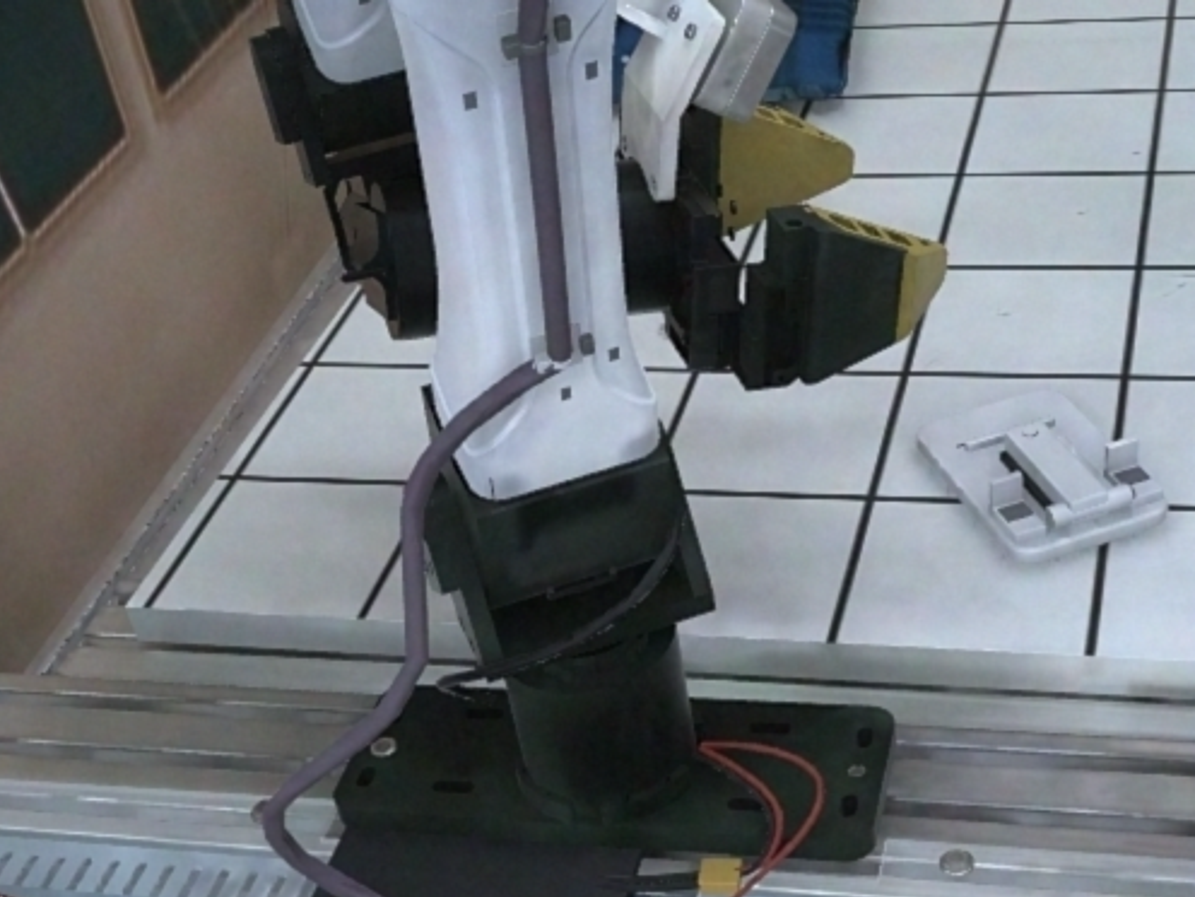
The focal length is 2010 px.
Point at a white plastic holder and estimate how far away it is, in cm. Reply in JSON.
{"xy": [1022, 452], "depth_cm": 83.6}
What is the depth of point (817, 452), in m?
0.891
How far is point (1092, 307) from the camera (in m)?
0.955
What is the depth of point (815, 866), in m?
0.709
